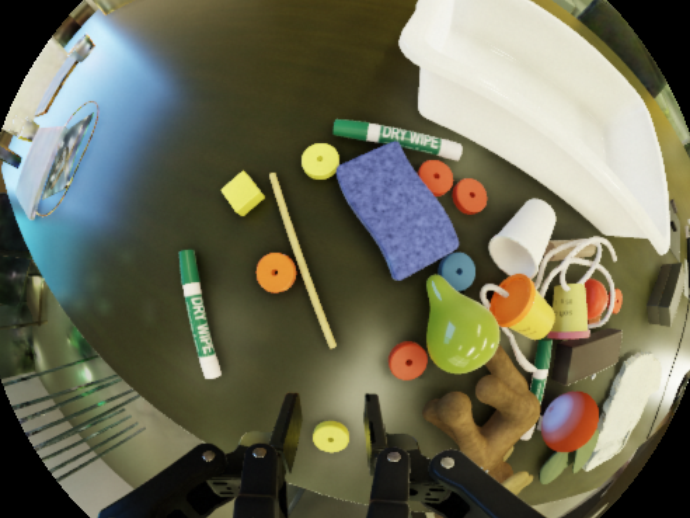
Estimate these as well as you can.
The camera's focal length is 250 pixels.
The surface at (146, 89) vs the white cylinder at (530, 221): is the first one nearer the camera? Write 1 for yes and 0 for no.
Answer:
0
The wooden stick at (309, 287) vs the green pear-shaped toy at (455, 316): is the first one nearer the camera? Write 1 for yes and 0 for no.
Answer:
0
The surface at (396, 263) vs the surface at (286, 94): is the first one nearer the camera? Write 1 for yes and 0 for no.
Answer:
1
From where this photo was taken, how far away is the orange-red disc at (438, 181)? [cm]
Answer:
20.9 cm
